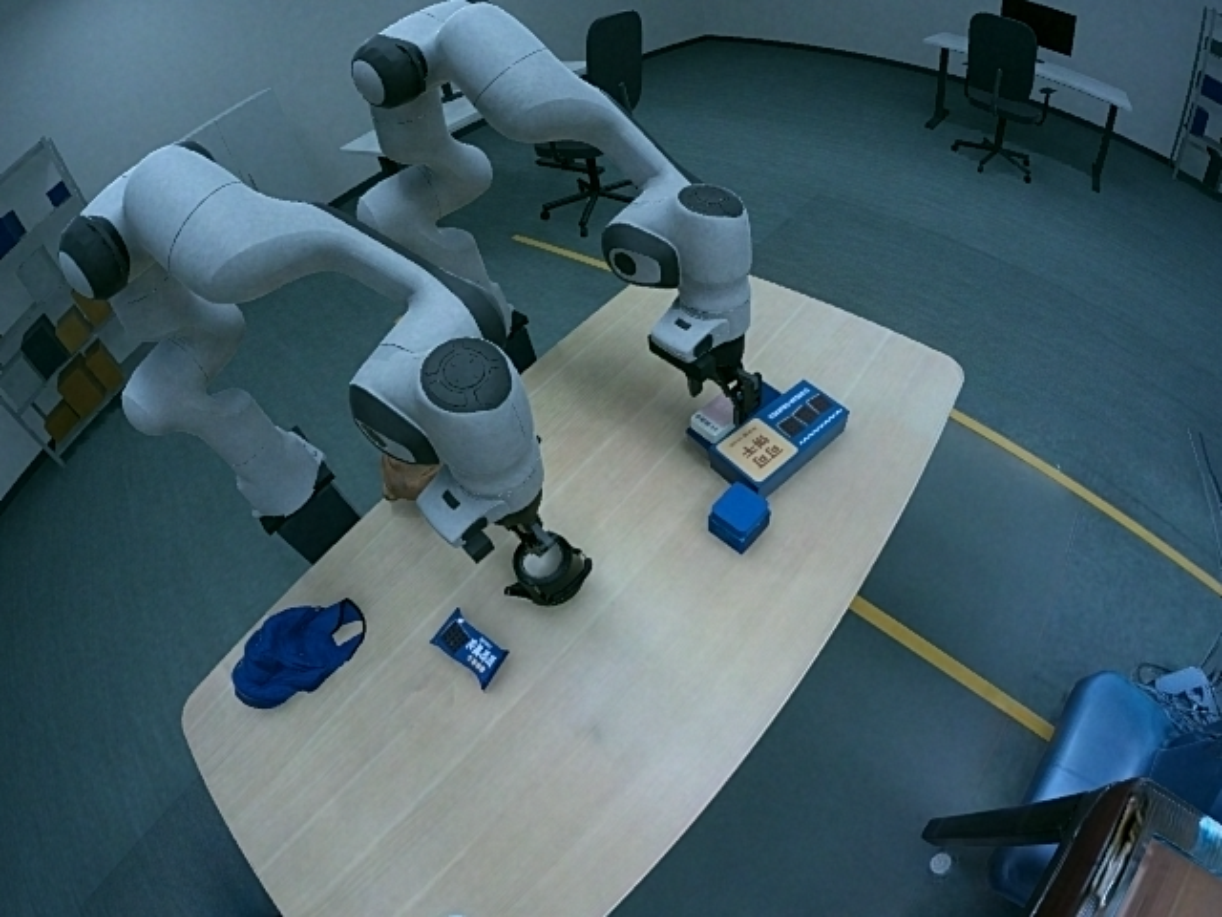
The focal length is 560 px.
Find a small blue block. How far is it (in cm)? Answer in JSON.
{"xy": [741, 507], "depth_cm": 72.0}
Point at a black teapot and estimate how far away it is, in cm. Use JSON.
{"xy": [537, 579], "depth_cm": 70.6}
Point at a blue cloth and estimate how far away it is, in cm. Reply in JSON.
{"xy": [306, 637], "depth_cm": 72.5}
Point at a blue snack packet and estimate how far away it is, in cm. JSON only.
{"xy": [468, 642], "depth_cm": 69.8}
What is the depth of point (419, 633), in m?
0.74
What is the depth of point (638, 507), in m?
0.81
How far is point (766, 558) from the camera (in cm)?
73.0
